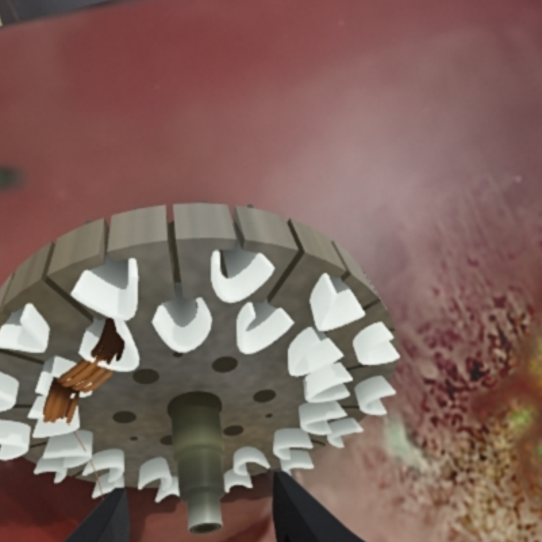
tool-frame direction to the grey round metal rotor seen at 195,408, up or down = Up.
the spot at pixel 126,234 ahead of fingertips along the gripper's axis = 9 mm.
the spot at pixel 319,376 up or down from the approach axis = Up.
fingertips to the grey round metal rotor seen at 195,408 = 29 mm.
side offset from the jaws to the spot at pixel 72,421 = Left by 39 mm.
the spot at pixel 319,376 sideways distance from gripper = Right by 39 mm.
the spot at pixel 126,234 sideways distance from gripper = Left by 16 mm.
